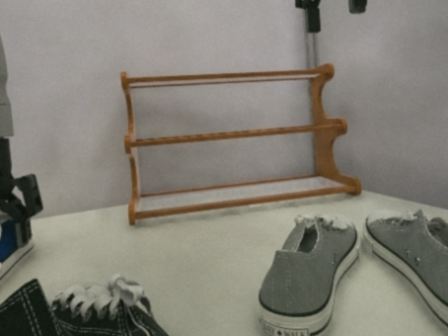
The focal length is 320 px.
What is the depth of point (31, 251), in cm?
51.4
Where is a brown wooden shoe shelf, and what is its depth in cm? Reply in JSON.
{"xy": [162, 207], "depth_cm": 66.7}
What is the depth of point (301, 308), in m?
0.266
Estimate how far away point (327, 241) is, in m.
0.333
